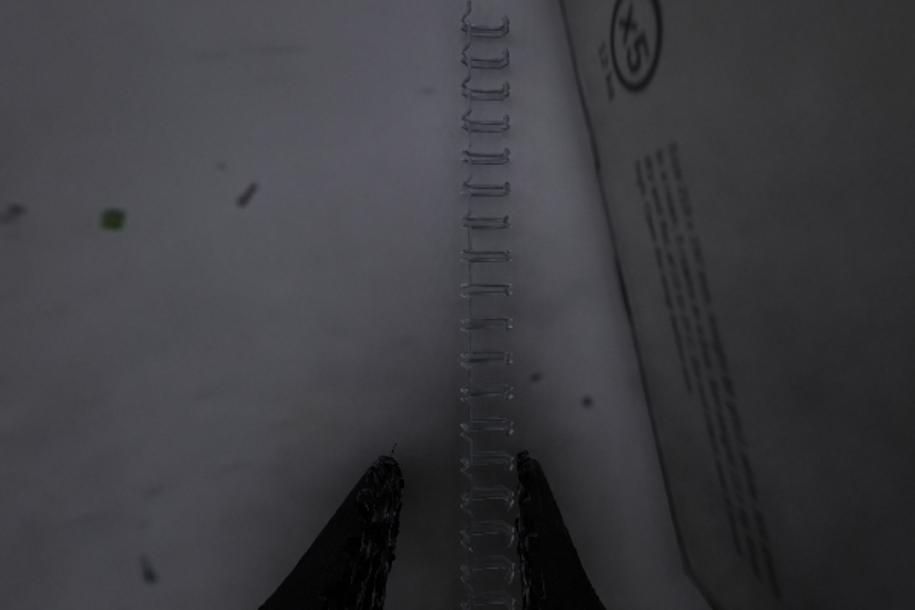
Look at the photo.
Operator: How far must I translate sideways so my jaws align with pixel 656,54?
Robot: Right by 3.8 centimetres.
Operator: How far forward must the end effector still travel before its fingertips draw level with pixel 694,147?
Robot: 0.7 centimetres.
Operator: Along the direction of approach, how far does pixel 656,54 lie ahead of the tips?
Robot: 2.0 centimetres.
